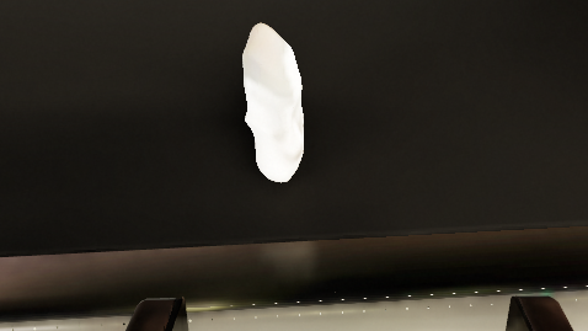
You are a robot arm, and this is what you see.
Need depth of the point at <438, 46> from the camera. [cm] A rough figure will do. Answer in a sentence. The distance between the lens and the point at <438, 46> is 24 centimeters.
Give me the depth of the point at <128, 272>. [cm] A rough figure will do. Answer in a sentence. The point at <128, 272> appears at a camera distance of 18 centimeters.
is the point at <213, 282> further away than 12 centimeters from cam yep
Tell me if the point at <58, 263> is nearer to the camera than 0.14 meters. nope
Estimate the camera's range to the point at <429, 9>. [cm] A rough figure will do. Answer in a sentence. The point at <429, 9> is at a depth of 26 centimeters.
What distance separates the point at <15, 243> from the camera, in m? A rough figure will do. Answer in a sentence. From where the picture was taken, the point at <15, 243> is about 0.19 meters away.
